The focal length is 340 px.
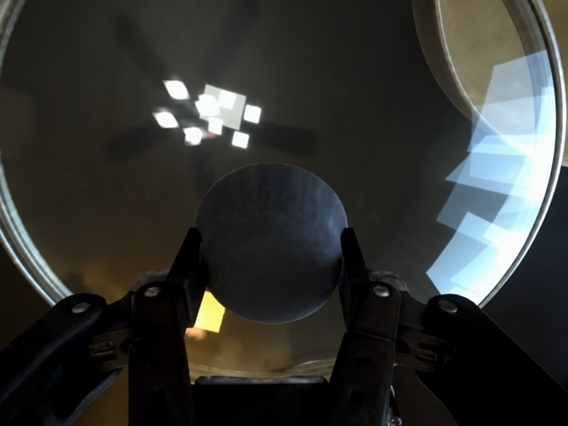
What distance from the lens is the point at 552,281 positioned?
0.36 m

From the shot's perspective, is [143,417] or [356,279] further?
[356,279]

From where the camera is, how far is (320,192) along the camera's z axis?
5.13 inches

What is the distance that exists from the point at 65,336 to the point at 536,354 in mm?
509

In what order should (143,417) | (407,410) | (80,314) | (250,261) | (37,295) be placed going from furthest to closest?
(407,410) → (37,295) → (250,261) → (80,314) → (143,417)

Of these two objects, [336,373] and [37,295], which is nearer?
[336,373]

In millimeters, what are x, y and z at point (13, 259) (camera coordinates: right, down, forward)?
(-136, 23, 170)

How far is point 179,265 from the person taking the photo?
0.12 m

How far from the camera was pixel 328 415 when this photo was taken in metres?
0.06

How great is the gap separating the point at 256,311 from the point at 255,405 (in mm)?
55

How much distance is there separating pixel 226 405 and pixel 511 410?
0.06 metres

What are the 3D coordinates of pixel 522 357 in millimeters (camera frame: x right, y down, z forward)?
(55, 34, 79)

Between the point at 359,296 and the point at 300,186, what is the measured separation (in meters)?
0.05

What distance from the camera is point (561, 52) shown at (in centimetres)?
25.1

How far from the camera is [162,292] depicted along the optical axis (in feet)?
0.33

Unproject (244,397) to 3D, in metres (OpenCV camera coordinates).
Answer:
(-0.008, 0.039, 0.072)

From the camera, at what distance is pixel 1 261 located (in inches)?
12.58

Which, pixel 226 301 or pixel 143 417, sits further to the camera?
pixel 226 301

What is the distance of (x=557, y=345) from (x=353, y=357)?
475mm

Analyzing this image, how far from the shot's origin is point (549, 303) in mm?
375

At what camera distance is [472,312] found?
9.1 centimetres

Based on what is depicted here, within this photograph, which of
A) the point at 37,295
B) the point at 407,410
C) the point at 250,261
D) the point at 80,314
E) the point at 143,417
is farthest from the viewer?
the point at 407,410
